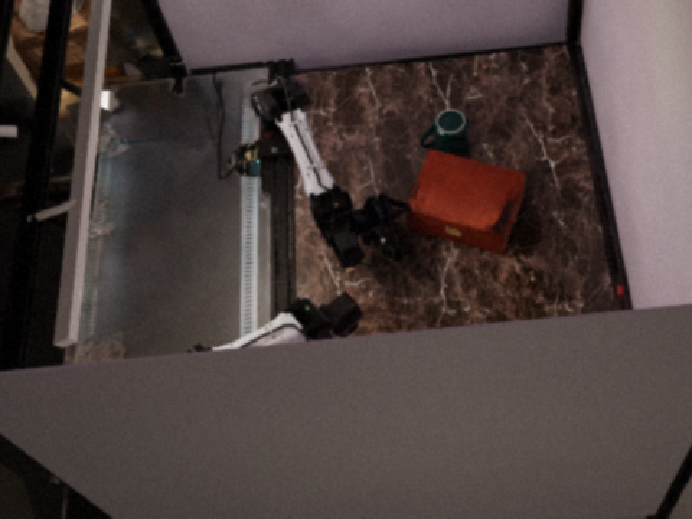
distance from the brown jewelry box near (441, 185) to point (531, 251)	0.8 feet
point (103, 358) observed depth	7.5 feet
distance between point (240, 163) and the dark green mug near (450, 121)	1.8 feet
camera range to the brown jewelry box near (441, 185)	7.5 feet
